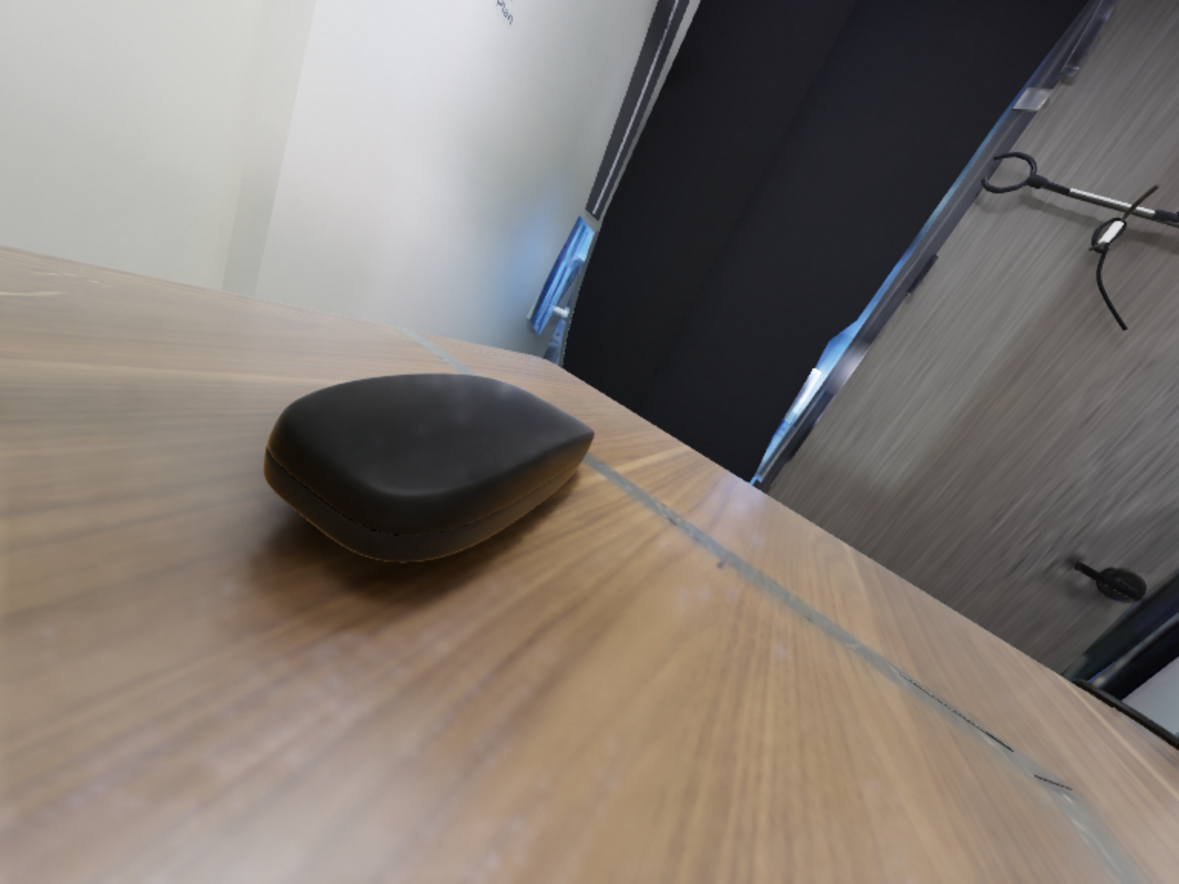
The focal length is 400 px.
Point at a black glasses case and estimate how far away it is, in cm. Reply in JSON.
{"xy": [475, 476], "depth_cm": 10.7}
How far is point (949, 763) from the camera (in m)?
0.15
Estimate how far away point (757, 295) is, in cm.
144.6
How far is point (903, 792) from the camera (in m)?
0.12
